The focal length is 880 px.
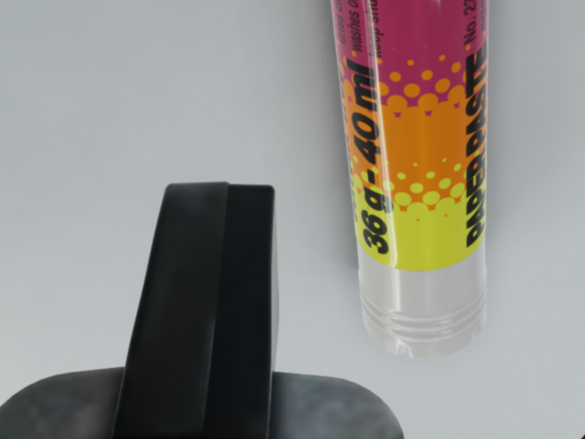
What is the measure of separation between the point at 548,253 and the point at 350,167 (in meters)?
0.07

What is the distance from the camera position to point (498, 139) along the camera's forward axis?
0.20 m

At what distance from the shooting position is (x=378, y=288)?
0.20m

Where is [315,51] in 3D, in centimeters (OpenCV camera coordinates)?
(0.5, -3.6, 18.8)

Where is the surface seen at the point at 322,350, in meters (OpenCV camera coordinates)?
(0.009, 0.037, 0.250)

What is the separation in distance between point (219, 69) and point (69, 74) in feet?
0.11

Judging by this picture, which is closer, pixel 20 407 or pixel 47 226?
pixel 20 407

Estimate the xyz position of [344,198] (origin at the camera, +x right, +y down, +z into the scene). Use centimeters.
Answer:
(1.3, -0.5, 21.4)

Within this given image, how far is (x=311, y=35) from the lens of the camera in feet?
0.61

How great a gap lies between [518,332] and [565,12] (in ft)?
0.32

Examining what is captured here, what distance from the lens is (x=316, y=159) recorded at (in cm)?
20.6

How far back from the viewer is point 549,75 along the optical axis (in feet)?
0.63

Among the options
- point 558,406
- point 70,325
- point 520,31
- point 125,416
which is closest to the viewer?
point 125,416

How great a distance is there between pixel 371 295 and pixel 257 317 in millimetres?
123

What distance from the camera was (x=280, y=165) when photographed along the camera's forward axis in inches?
8.18

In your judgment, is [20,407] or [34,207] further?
[34,207]

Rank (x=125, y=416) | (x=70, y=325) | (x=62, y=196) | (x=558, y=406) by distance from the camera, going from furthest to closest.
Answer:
(x=558, y=406)
(x=70, y=325)
(x=62, y=196)
(x=125, y=416)

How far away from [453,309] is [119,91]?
0.09 metres

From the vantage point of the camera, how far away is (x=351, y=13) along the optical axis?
15.5cm

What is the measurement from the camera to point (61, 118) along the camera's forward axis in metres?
0.20

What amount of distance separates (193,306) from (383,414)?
0.066ft

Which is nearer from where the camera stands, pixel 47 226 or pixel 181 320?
pixel 181 320

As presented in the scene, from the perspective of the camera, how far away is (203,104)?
0.645ft
